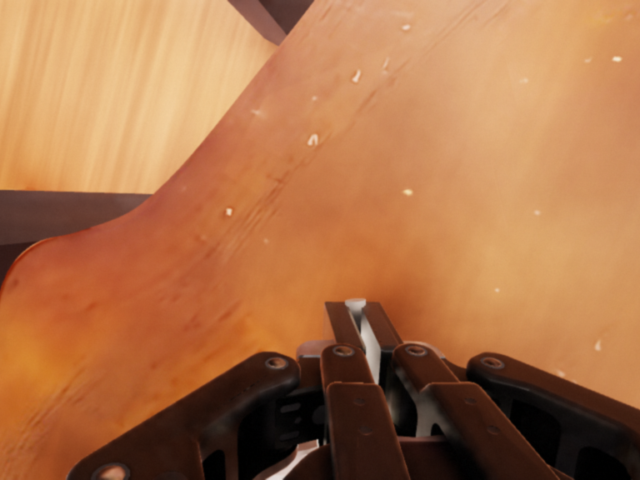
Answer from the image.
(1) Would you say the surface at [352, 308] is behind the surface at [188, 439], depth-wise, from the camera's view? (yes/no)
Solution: yes
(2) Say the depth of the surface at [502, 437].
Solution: 8.7 cm
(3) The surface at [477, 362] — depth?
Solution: 12.3 cm
